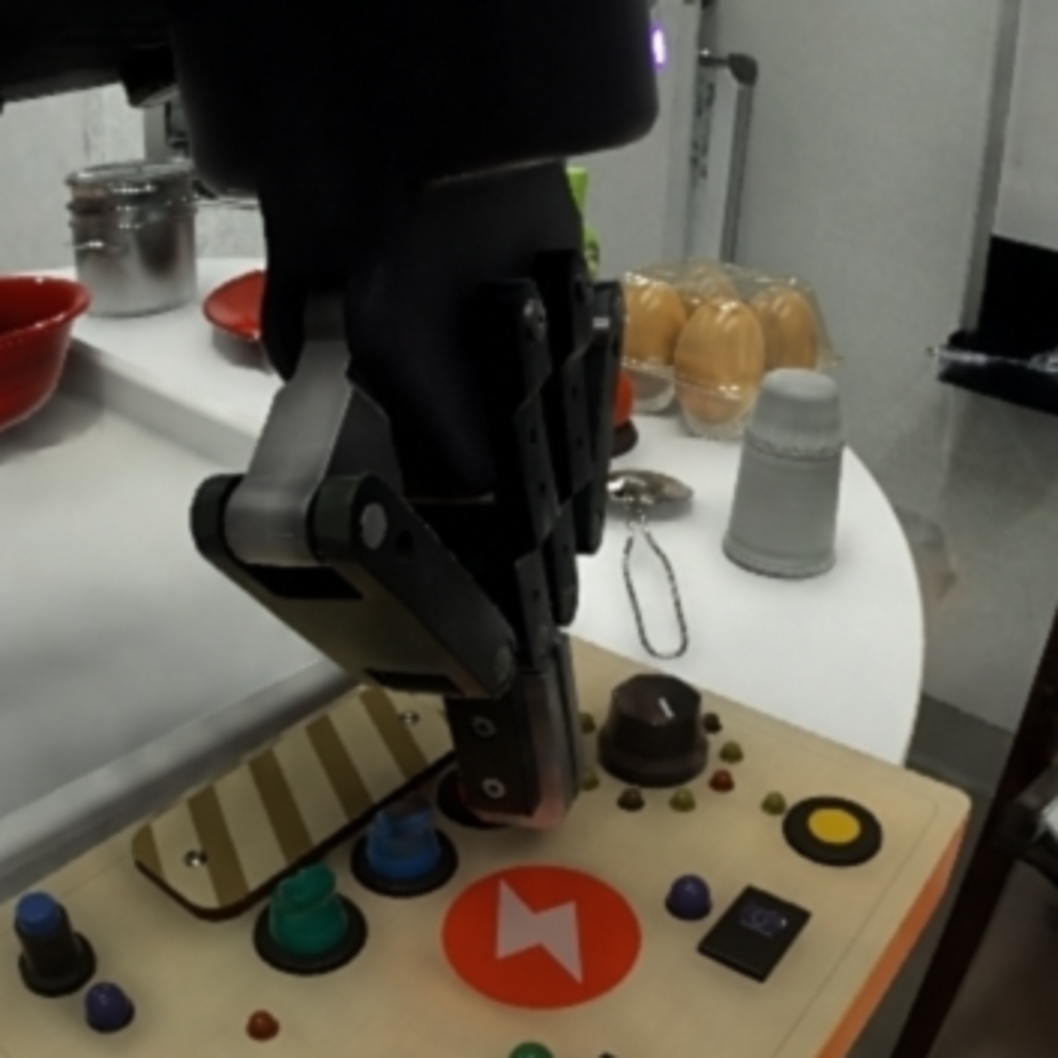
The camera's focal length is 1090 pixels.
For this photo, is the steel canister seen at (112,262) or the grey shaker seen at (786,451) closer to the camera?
grey shaker
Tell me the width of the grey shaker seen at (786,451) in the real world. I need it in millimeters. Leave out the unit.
39
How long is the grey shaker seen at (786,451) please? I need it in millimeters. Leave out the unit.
78
